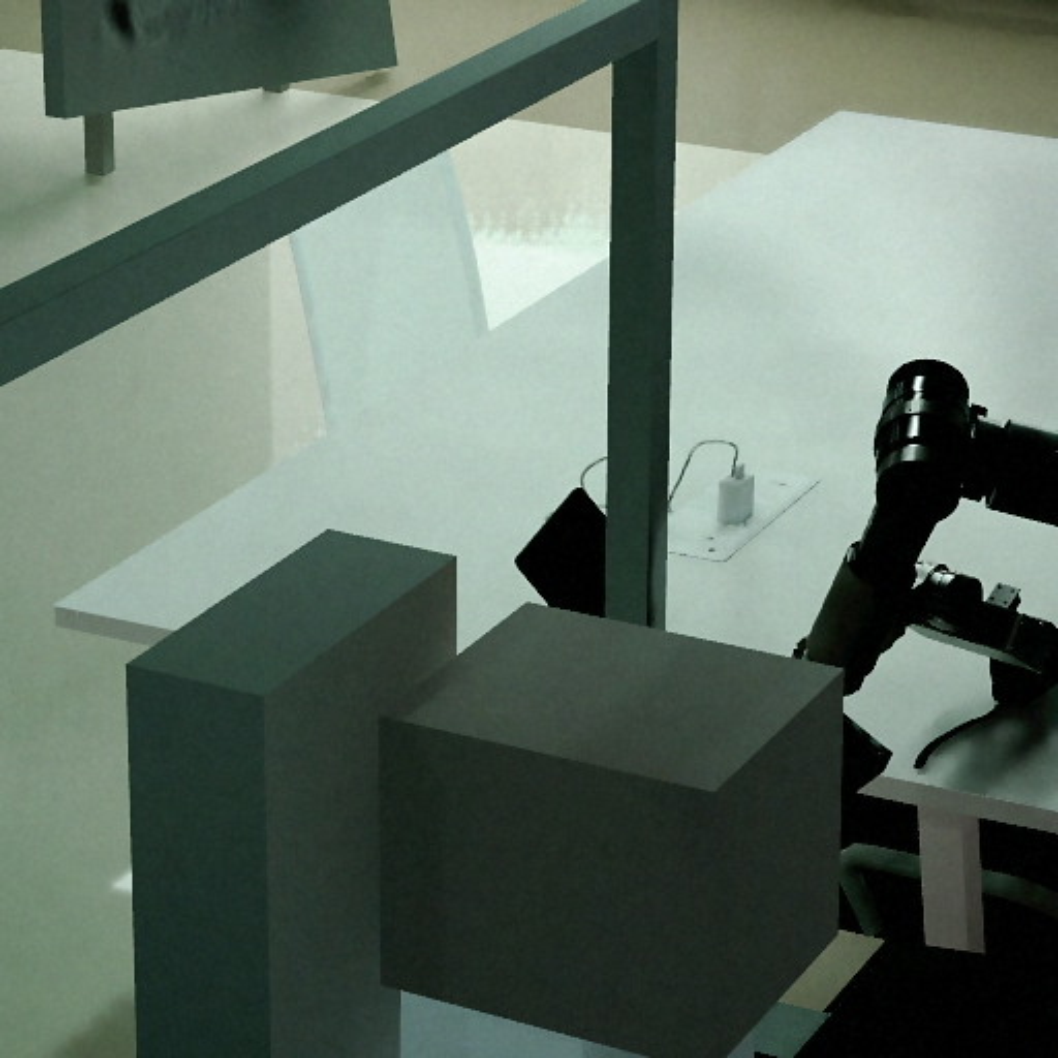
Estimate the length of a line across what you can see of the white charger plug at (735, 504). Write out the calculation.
Physical span ≈ 5.7 cm
Endpoints: (735, 479), (735, 526)
Span in the image = 526 - 479 = 47 px
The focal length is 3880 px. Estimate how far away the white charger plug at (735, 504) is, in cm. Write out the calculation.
Depth = focal length · physical span / span in the image = 3880 · 5.7 / 47 = 470.6 cm
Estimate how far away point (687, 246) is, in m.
5.539
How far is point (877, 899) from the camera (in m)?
4.281
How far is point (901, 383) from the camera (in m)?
3.425
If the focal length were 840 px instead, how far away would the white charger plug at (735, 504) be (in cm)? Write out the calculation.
Depth = focal length · physical span / span in the image = 840 · 5.7 / 47 = 101.9 cm
